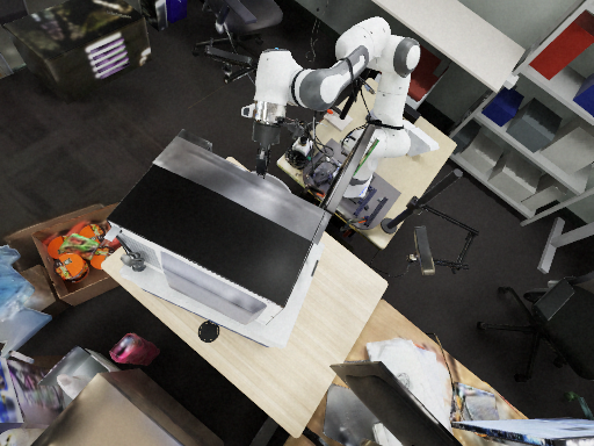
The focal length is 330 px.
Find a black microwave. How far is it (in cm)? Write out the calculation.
Pixel: (233, 236)
Edges: (165, 148), (321, 237)
Span in pixels = √((321 − 165)² + (237 − 148)²) = 180 px
Physical span ≈ 43.7 cm
Depth = focal length × physical span ÷ span in pixels = 330 × 43.7 ÷ 180 = 80.1 cm
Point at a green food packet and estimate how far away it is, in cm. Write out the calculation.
Pixel: (70, 244)
Edges: (65, 240), (95, 252)
Span in pixels = √((95 − 65)² + (252 − 240)²) = 32 px
Physical span ≈ 17.4 cm
Depth = focal length × physical span ÷ span in pixels = 330 × 17.4 ÷ 32 = 179.4 cm
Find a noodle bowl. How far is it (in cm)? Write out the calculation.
Pixel: (66, 271)
Edges: (69, 253), (69, 278)
Span in pixels = 278 − 253 = 25 px
Physical span ≈ 13.7 cm
Depth = focal length × physical span ÷ span in pixels = 330 × 13.7 ÷ 25 = 180.8 cm
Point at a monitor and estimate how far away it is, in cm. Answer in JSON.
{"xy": [353, 418], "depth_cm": 121.3}
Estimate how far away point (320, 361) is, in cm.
122.8
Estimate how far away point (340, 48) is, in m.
0.94
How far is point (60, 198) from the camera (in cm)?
201.9
